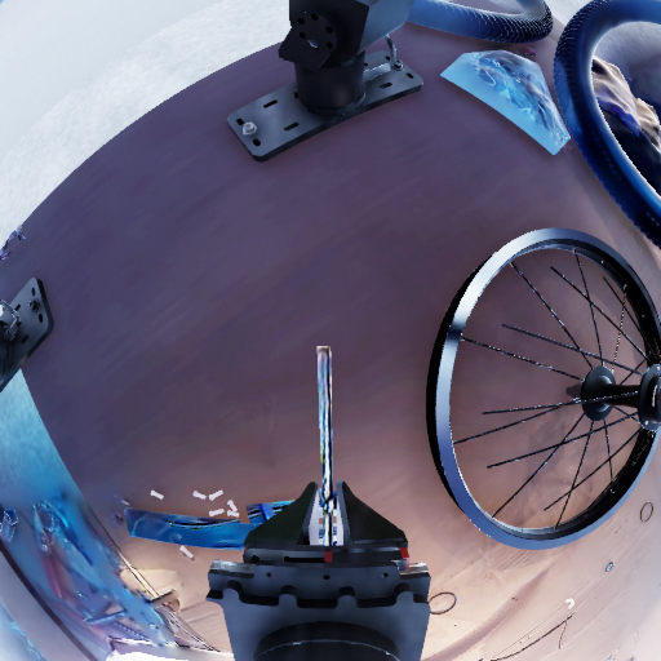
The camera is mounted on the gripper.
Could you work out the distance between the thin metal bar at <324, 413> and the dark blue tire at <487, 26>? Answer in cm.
48.9 centimetres.

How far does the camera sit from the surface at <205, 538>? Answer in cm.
22.7 centimetres.

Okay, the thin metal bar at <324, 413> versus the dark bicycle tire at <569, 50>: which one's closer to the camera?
The thin metal bar.

